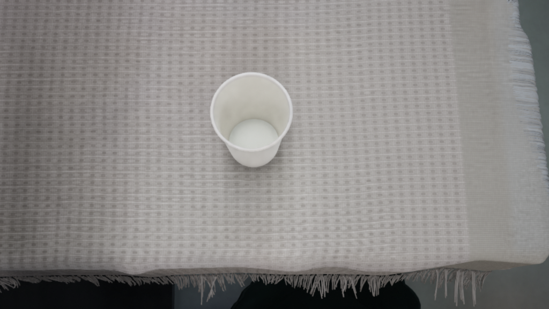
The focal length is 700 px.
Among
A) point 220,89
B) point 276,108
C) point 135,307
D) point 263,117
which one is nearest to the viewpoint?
point 220,89

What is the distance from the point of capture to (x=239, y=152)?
64.9cm

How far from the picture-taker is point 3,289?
123.5cm

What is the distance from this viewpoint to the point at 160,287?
1239mm

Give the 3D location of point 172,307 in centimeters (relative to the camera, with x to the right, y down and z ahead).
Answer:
(-18.0, 27.0, 124.4)

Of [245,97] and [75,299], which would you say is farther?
[75,299]

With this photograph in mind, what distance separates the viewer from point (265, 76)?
63.7cm

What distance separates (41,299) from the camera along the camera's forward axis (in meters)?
1.23

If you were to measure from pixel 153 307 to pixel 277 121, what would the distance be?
644 millimetres

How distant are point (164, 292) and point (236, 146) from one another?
0.69 metres

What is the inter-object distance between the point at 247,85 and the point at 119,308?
70.7 cm

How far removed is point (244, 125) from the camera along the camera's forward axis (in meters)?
0.73

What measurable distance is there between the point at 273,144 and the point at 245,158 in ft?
0.20

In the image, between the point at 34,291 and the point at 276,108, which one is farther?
the point at 34,291

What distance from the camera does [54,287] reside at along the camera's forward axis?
1237 mm

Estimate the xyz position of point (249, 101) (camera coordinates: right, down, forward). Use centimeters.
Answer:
(-2.4, -5.2, 69.0)

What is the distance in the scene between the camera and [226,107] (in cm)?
67.2
